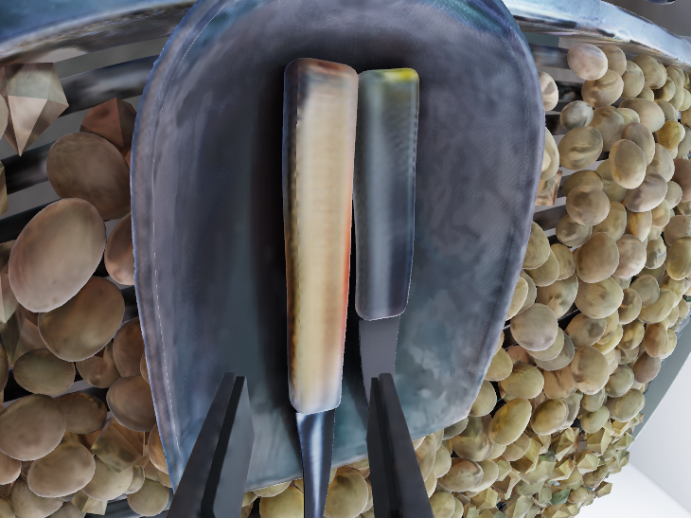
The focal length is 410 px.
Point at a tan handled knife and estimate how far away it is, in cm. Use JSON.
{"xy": [332, 139], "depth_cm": 16.3}
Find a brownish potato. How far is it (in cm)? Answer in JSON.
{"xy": [601, 253], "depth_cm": 28.2}
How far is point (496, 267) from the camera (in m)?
0.21
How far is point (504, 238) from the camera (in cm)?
19.8
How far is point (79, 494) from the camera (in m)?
0.22
